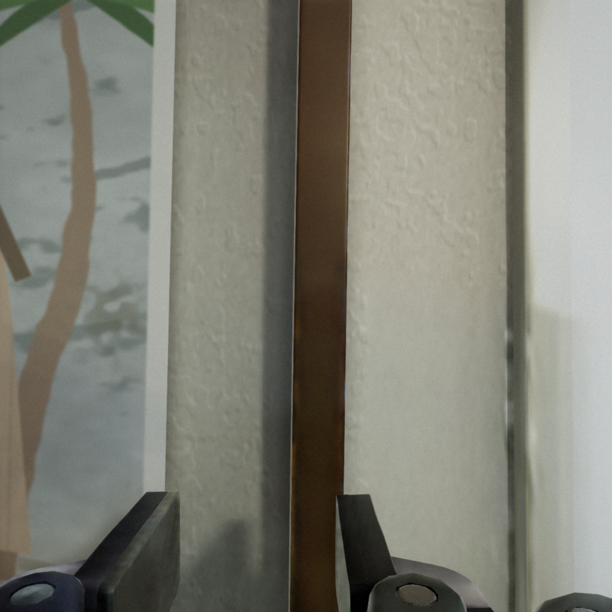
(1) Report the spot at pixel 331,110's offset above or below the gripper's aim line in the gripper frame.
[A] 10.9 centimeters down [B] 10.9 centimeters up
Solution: [B] 10.9 centimeters up
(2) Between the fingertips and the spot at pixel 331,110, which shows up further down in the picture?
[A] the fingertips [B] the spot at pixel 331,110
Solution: [A] the fingertips
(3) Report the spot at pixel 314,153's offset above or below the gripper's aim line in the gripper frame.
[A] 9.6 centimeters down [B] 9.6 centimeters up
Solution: [B] 9.6 centimeters up
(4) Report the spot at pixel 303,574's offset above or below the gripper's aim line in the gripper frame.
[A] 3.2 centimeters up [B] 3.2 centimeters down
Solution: [B] 3.2 centimeters down
